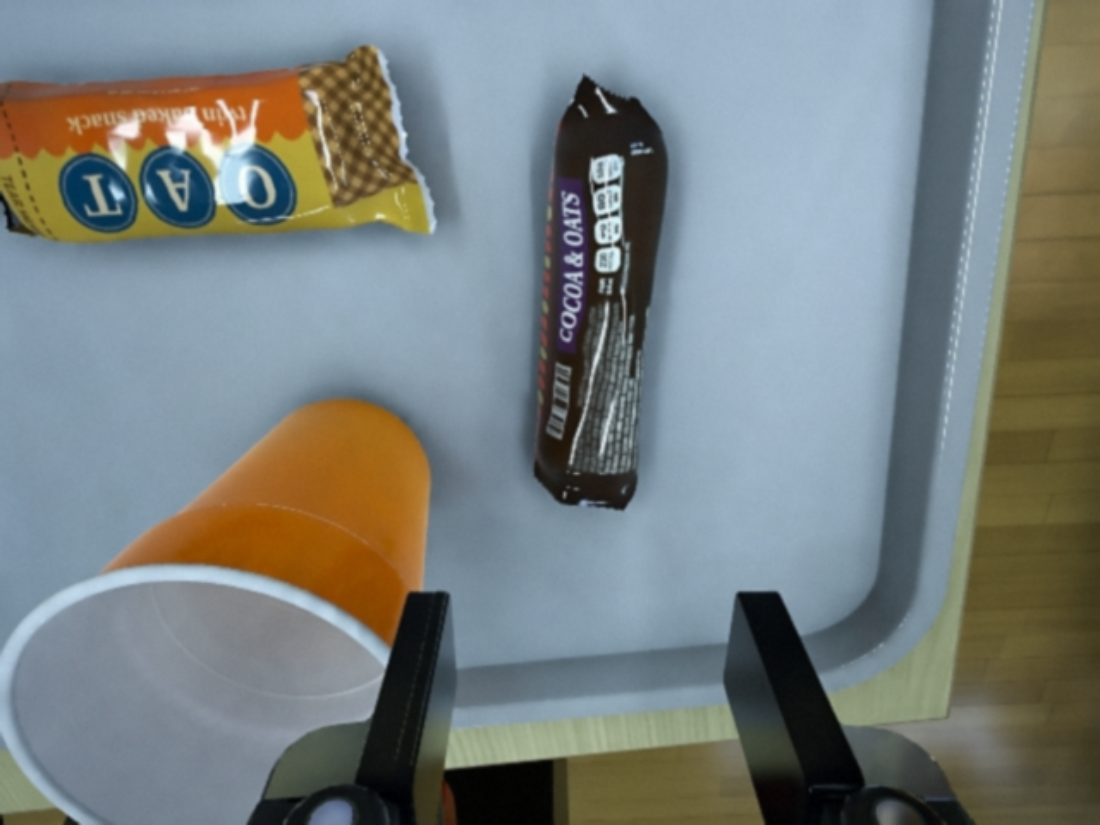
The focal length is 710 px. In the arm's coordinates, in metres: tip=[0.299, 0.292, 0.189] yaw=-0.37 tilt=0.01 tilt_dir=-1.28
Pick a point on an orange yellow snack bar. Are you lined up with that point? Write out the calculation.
Orange yellow snack bar: at (289, 131)
Where the gripper would land: (571, 382)
Offset right in the image ~ -0.076 m
Offset up in the image ~ 0.074 m
Image right, in the arm's axes = (cos(yaw), sin(yaw)) = (cos(-0.37), sin(-0.37)) = (0.932, -0.362)
Image up, in the arm's axes = (-sin(yaw), cos(yaw)) = (0.362, 0.932)
Move = offset right * image right + offset up * image up = -0.076 * (0.932, -0.362) + 0.074 * (0.362, 0.932) = (-0.044, 0.096) m
Target = tip + move = (0.299, 0.292) + (-0.044, 0.096) = (0.255, 0.388) m
Length of the move = sqrt((-0.044)**2 + 0.096**2) = 0.106 m
Lined up (within 0.02 m)? 0.106 >= 0.02, so no
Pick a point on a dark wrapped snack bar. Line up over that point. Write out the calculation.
Dark wrapped snack bar: at (624, 207)
Where the gripper would land: (571, 382)
Offset right in the image ~ 0.014 m
Offset up in the image ~ 0.055 m
Image right, in the arm's axes = (cos(yaw), sin(yaw)) = (cos(-0.37), sin(-0.37)) = (0.932, -0.362)
Image up, in the arm's axes = (-sin(yaw), cos(yaw)) = (0.362, 0.932)
Move = offset right * image right + offset up * image up = 0.014 * (0.932, -0.362) + 0.055 * (0.362, 0.932) = (0.033, 0.046) m
Target = tip + move = (0.299, 0.292) + (0.033, 0.046) = (0.332, 0.338) m
Length of the move = sqrt(0.033**2 + 0.046**2) = 0.057 m
Lined up to begin with (within 0.02 m)? 0.057 >= 0.02, so no
